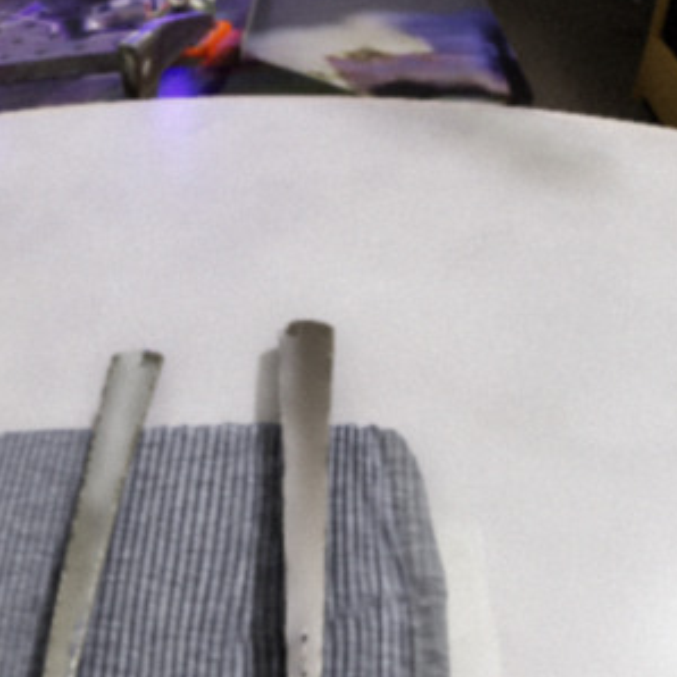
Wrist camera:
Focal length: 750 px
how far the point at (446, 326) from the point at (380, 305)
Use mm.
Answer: Going straight from the point at (446, 326) to the point at (380, 305) covers 22 millimeters.
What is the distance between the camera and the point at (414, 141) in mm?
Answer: From the lens, the point at (414, 141) is about 316 millimeters away.
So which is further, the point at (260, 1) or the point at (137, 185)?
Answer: Ranking the point at (260, 1) and the point at (137, 185) by depth, the farther comes out as the point at (260, 1).
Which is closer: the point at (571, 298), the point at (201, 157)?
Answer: Comparing the point at (571, 298) with the point at (201, 157), the nearer to the camera is the point at (571, 298).
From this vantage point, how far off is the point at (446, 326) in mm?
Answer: Relative to the camera, the point at (446, 326) sits at a depth of 236 millimeters.
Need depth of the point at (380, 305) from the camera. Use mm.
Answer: The camera depth at the point at (380, 305) is 241 millimeters.
